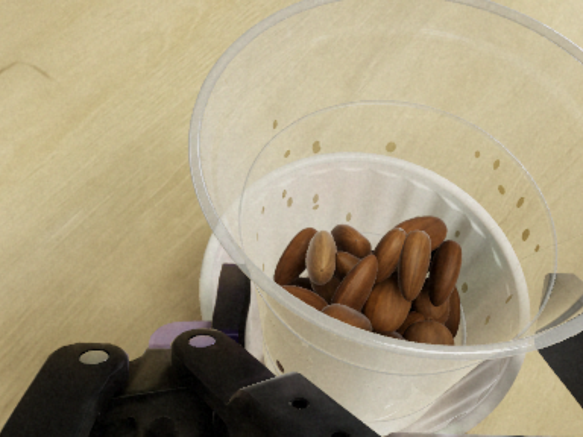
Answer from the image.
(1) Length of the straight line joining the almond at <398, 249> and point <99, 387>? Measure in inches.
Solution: Approximately 4.4in.
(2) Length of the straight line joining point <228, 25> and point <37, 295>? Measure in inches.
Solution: Approximately 8.1in.
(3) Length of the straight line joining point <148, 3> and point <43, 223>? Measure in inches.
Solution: Approximately 6.7in.
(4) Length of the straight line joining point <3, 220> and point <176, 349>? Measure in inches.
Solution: Approximately 9.6in.
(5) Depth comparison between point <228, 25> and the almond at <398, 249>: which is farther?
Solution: It would be point <228, 25>.
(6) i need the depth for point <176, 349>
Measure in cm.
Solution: Roughly 11.4cm from the viewpoint.
